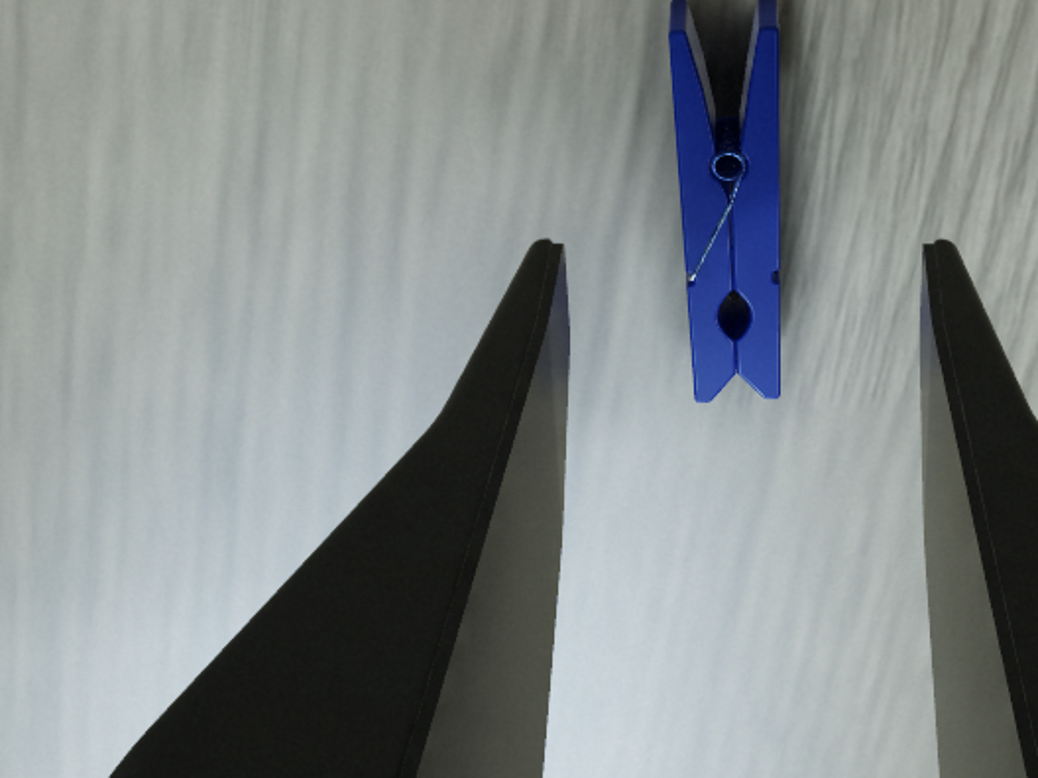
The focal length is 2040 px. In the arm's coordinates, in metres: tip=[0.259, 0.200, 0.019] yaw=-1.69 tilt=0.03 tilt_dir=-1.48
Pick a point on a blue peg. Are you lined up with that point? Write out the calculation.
Blue peg: pixel (726, 252)
Where the gripper would land: (742, 203)
Gap right in the image: about -0.001 m
Gap up in the image: about -0.006 m
Image right, in the arm's axes = (cos(yaw), sin(yaw)) = (cos(-1.69), sin(-1.69)) = (-0.119, -0.993)
Image up, in the arm's axes = (-sin(yaw), cos(yaw)) = (0.993, -0.119)
Move = gap right * image right + gap up * image up = -0.001 * (-0.119, -0.993) + (-0.006) * (0.993, -0.119) = (-0.006, 0.002) m
Target = tip + move = (0.259, 0.200) + (-0.006, 0.002) = (0.253, 0.202) m
Length of the move = sqrt((-0.006)^2 + 0.002^2) = 0.006 m
Lined up (within 0.02 m)? 0.006 < 0.02, so yes
